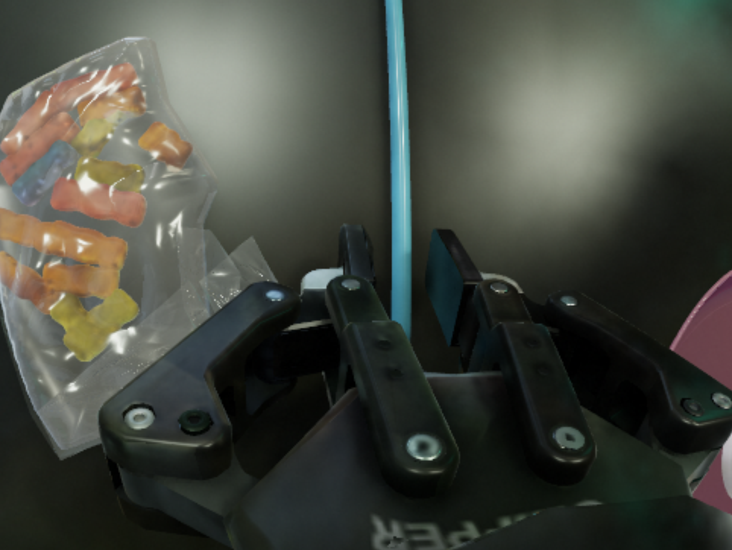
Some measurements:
Query: The spot at pixel (148, 462) is how far from the camera? In centimetres, please. Return JSON.
Result: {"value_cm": 8}
Query: How far does the blue straw near (398, 111) lie from the point of view of this shot? In centimetres, please. Return JSON.
Result: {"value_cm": 19}
Query: Which is farther away in this picture, the spot at pixel (164, 38) or the spot at pixel (504, 520)? Return JSON.
Result: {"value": "spot at pixel (164, 38)"}
Query: the depth at the spot at pixel (251, 12)? In centimetres, please. Return JSON.
Result: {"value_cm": 19}
Query: What distance separates the spot at pixel (473, 90) from the camera? In centimetres, please. Return JSON.
Result: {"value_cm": 20}
Query: From where this photo was taken, how far away is the spot at pixel (620, 222)? In centimetres, please. Return JSON.
Result: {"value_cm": 21}
Query: How far from the camera would you say the spot at pixel (22, 541) is? In centimetres, please. Return JSON.
Result: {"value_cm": 16}
